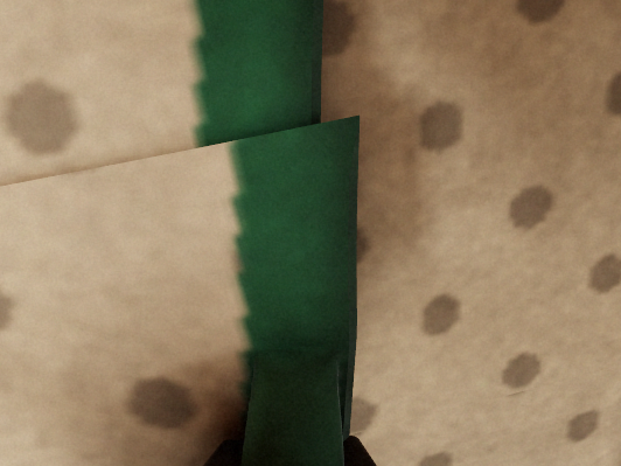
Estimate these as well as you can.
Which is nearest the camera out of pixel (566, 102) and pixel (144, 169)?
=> pixel (144, 169)
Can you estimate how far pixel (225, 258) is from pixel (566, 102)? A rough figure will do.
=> 0.07 meters
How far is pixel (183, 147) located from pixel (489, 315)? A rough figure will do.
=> 0.08 meters
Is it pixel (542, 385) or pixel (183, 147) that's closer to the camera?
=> pixel (183, 147)
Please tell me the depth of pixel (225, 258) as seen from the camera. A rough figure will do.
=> 0.08 meters
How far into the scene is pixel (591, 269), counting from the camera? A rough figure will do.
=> 0.14 meters
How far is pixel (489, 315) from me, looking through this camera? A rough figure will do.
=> 0.13 meters
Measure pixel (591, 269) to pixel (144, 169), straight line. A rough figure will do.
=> 0.10 meters
